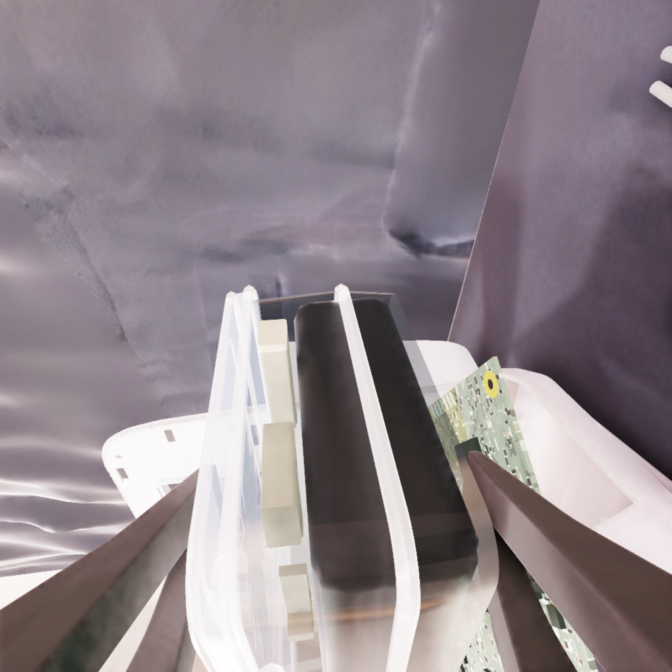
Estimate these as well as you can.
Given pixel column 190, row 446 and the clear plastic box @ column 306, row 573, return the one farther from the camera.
pixel column 190, row 446
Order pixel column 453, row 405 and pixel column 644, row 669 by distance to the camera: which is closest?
pixel column 644, row 669
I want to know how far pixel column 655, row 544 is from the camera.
~5.7 inches
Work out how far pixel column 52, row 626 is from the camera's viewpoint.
~2.1 inches
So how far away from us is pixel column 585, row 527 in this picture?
~2.7 inches
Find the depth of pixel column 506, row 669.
~3.3 inches
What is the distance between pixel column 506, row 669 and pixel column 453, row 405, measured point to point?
~4.5 inches
